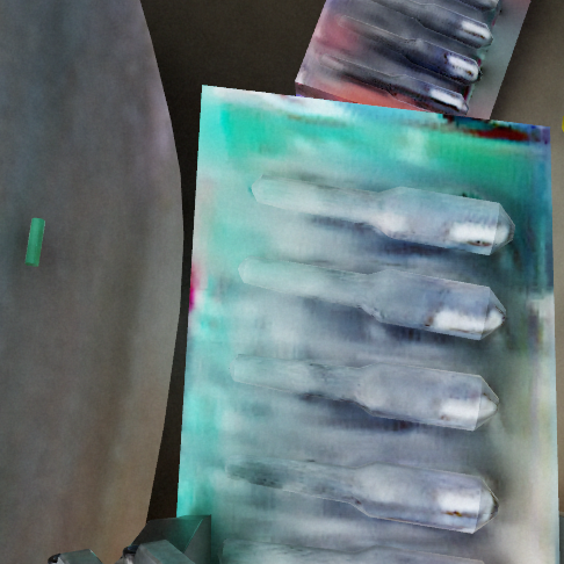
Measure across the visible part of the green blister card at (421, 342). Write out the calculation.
Actual span ~ 9.4 cm
Opposite edges: (187, 341), (554, 344)
Span in pixels = sqrt((554 - 187)**2 + (344 - 341)**2) = 367 px
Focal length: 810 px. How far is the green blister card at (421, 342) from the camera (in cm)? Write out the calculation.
Distance from the camera = focal length * actual span / span in pixels = 810 * 9.4 / 367 = 20.7 cm
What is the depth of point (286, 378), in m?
0.201
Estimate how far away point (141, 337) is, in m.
0.294
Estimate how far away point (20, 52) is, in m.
0.214
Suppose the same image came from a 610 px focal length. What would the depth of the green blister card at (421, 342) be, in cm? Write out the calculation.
Distance from the camera = focal length * actual span / span in pixels = 610 * 9.4 / 367 = 15.6 cm
